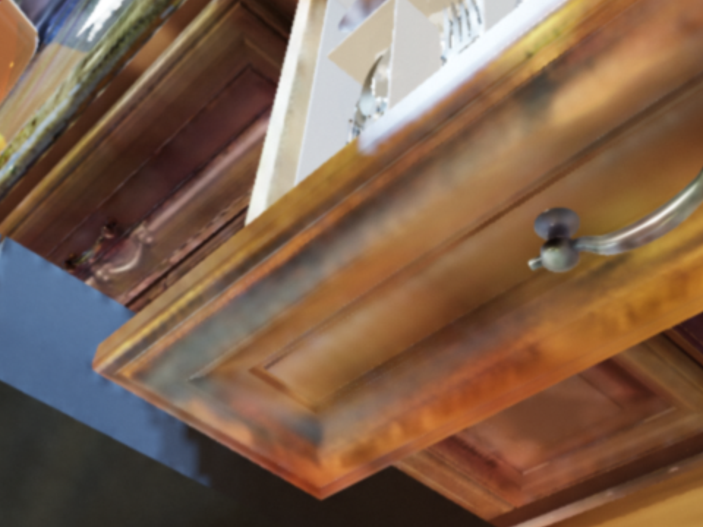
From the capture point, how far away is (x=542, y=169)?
1.149 feet

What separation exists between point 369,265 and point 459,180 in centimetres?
6.2

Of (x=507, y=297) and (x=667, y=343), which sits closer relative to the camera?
(x=507, y=297)

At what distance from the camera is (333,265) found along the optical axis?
38.4 cm

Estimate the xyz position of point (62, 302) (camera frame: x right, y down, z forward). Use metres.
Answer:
(-0.193, 0.026, 0.620)

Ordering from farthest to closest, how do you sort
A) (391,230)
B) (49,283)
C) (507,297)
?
(49,283) → (507,297) → (391,230)

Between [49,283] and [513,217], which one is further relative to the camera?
[49,283]

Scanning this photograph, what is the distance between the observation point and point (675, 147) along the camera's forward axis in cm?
33.9

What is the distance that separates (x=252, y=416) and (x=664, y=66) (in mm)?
261

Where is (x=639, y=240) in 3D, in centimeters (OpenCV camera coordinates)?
(10.0, -0.8, 32.9)

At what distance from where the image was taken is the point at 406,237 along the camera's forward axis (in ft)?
1.233

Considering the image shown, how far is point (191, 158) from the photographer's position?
34.46 inches

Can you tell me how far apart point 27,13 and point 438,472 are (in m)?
0.784

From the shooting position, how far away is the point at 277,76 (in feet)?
2.632

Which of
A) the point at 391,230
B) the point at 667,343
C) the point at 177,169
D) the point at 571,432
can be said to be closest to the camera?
the point at 391,230

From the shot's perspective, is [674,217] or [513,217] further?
[513,217]

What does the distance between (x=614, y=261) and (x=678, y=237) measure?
1.05 inches

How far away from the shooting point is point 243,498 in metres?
0.607

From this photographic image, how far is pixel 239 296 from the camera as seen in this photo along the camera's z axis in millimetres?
404

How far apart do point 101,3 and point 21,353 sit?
0.432 meters

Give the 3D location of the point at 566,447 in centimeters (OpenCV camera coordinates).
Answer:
(26.6, 22.8, 116.3)

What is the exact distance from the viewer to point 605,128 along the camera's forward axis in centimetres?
33.5
